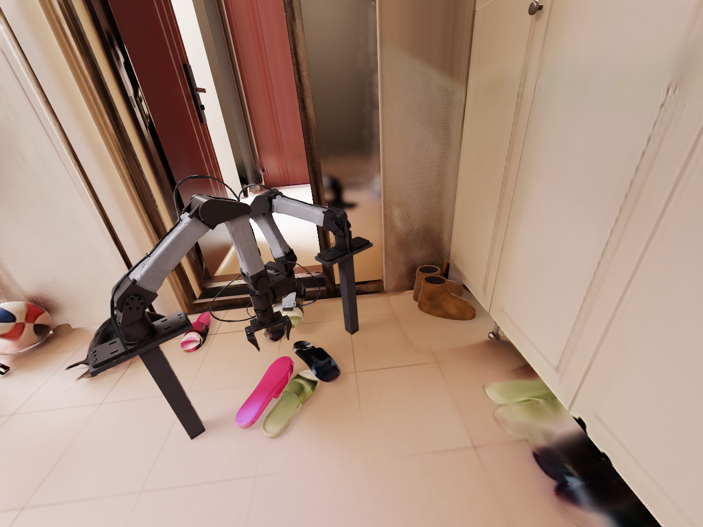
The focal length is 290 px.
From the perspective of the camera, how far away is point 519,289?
866 mm

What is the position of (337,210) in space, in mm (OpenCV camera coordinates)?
(-48, -183, 984)

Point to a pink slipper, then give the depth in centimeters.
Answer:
[266,388], 92.5 centimeters

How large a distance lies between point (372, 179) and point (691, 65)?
0.89 m

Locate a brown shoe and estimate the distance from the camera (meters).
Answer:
[429, 300], 1.240 meters

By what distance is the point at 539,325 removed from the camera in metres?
0.79

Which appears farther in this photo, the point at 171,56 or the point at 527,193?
the point at 171,56

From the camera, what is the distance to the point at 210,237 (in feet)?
5.72

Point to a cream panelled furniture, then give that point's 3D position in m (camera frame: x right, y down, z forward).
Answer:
(480,190), at (0.463, -0.264, 1.025)

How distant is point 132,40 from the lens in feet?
3.97

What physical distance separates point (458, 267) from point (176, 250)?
1089mm

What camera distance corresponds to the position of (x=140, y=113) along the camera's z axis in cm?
127.0

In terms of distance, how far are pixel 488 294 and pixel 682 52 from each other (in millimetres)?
762

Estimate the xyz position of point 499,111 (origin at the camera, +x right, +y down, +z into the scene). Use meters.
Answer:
(0.448, -0.460, 0.863)

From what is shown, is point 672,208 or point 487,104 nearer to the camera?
point 672,208

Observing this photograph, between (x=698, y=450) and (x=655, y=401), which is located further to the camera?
(x=655, y=401)

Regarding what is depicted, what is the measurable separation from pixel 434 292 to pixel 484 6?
3.206 ft

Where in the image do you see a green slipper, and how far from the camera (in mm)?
(300, 383), 943 mm

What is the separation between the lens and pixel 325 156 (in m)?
1.15

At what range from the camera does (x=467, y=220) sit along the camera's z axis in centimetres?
114.9

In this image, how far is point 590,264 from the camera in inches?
24.11
